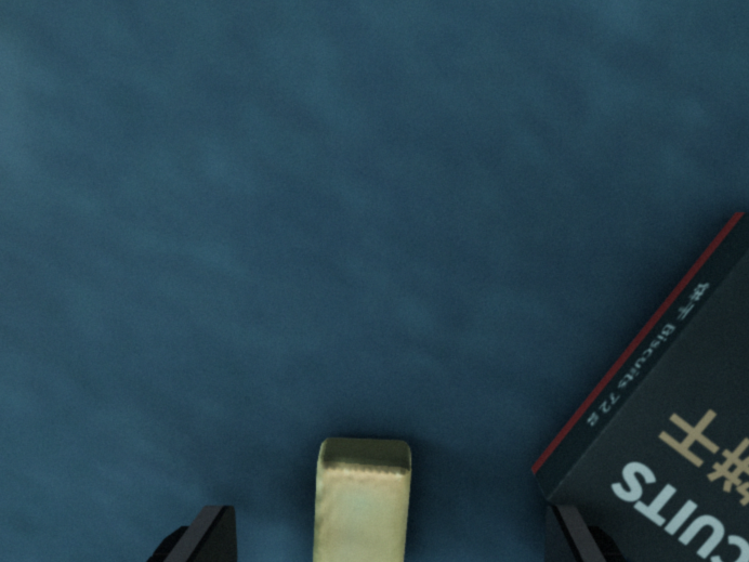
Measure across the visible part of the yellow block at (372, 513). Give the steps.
Real size ≈ 2.6 cm
Endpoints: (315, 509), (407, 516)
Size in the image = √((407 − 315)² + (516 − 509)²) = 92 px
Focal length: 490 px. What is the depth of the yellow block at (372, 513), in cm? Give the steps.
Depth = focal length × real size / size in the image = 490 × 2.6 / 92 = 13.8 cm
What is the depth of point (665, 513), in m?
0.133
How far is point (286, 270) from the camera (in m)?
0.140
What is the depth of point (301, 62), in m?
0.131
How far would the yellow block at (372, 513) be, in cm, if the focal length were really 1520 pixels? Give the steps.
Depth = focal length × real size / size in the image = 1520 × 2.6 / 92 = 43.0 cm
